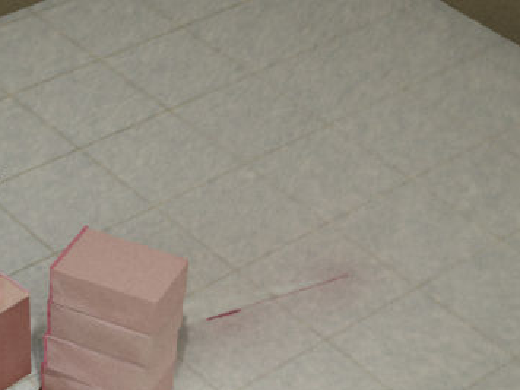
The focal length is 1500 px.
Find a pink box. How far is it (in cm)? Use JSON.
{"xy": [126, 285], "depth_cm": 377.1}
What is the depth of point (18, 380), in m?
4.169
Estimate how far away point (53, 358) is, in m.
3.995
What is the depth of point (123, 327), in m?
3.825
